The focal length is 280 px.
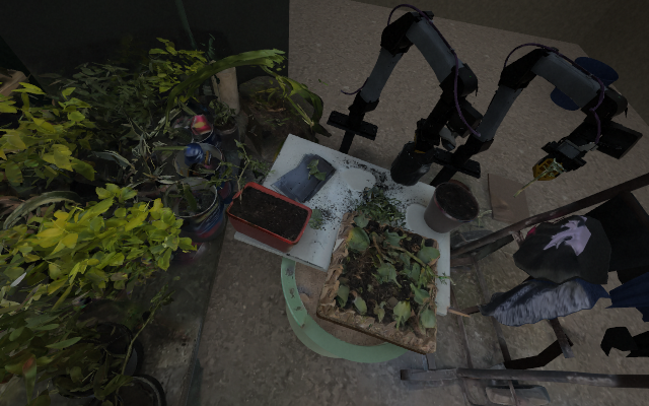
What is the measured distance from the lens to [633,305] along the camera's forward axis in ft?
2.11

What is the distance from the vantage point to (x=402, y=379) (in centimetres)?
100.3

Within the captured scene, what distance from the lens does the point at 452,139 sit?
2.876 feet

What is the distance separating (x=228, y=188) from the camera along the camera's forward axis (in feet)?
3.64

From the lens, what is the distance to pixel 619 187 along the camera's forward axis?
0.72 m

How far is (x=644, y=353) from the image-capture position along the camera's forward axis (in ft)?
2.08

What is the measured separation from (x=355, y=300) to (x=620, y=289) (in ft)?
2.11

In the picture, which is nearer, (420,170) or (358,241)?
(358,241)

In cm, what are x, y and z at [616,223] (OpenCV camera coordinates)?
(75.7, 5.4, 72.0)

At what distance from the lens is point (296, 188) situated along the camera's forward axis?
36.00 inches

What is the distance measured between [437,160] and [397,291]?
0.64 metres

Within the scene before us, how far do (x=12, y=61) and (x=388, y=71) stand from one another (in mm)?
1360

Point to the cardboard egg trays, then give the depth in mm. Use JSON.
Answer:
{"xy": [362, 266], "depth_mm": 737}

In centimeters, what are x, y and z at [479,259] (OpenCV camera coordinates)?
(65.9, 24.0, 118.1)

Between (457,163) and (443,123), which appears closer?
(443,123)

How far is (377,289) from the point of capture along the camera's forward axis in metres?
0.71

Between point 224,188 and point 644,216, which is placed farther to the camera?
point 224,188

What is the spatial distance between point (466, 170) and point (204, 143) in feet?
3.40
